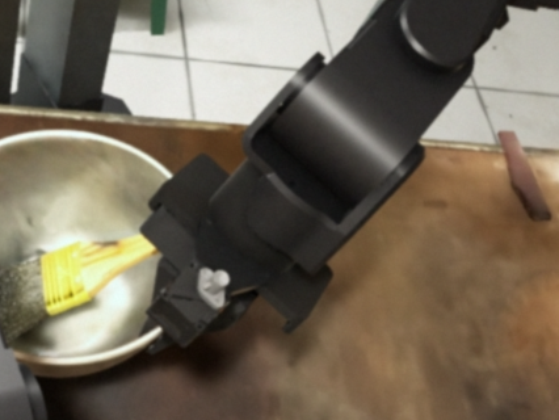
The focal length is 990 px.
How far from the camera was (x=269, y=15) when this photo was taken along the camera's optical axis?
205.3cm

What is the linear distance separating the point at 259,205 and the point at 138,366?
227 mm

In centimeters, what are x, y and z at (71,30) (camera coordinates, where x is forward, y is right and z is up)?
(83.7, -17.8, 15.4)

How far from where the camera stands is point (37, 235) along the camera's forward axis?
0.662m

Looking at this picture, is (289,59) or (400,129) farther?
(289,59)

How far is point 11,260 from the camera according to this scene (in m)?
0.650

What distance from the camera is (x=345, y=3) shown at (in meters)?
2.150

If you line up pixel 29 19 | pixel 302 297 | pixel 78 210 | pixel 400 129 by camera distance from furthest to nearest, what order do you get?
pixel 29 19, pixel 78 210, pixel 302 297, pixel 400 129

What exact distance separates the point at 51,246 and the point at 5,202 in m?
0.045

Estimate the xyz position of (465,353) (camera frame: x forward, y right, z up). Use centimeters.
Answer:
(75.6, 13.9, -10.8)

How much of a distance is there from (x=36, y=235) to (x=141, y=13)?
1351mm

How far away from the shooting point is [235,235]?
50.8 cm

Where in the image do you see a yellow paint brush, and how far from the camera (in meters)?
(89, 263), 0.613 meters

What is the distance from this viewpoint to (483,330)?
30.53 inches

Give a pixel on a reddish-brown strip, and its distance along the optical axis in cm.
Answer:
(526, 194), 87.7 cm

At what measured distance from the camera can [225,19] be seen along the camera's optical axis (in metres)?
2.005

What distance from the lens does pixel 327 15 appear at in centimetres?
210.6

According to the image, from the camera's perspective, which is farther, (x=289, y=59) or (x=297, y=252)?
(x=289, y=59)

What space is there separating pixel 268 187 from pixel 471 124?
1581mm
